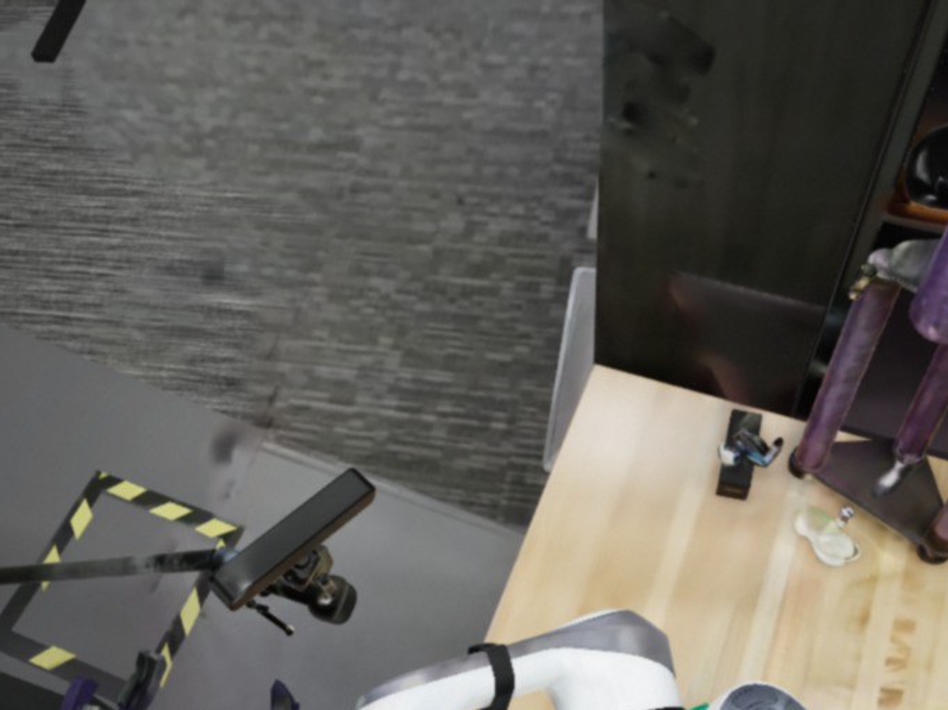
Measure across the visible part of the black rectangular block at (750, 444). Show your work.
True span ~ 12.2 cm
Endpoints: (731, 498), (761, 415)
Apparent span = sqrt((761 - 731)**2 + (498 - 415)**2) = 88 px
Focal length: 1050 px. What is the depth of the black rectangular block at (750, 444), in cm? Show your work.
Depth = focal length * true span / apparent span = 1050 * 12.2 / 88 = 145.6 cm
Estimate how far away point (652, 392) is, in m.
1.507
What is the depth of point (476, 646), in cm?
77.9
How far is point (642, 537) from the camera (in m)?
1.390
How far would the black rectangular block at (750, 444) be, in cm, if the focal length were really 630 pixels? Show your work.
Depth = focal length * true span / apparent span = 630 * 12.2 / 88 = 87.3 cm
